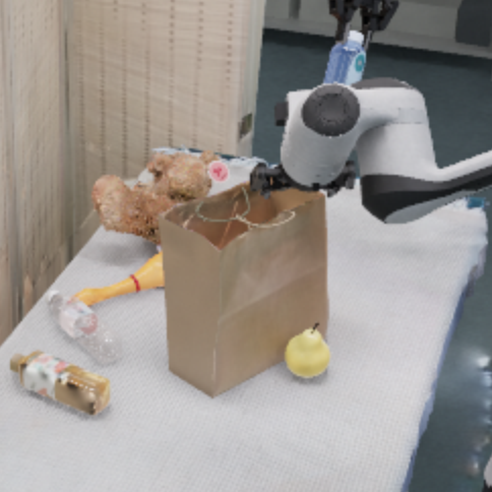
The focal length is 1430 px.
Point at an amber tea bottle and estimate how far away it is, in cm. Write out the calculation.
Location: (90, 393)
Opposite edges: (18, 362), (109, 401)
Apparent size = sqrt((109 - 18)**2 + (401 - 362)**2) = 99 px
Real size ~ 16.3 cm
Distance from the camera = focal length * real size / apparent size = 1430 * 16.3 / 99 = 235.4 cm
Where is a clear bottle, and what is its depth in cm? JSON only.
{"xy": [106, 338], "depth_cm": 240.0}
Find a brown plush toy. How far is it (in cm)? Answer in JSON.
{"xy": [151, 198], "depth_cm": 269.0}
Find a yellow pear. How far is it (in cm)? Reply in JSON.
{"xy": [314, 348], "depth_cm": 236.0}
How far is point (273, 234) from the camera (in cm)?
232.7
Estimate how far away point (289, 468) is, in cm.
218.1
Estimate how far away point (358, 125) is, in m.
1.760
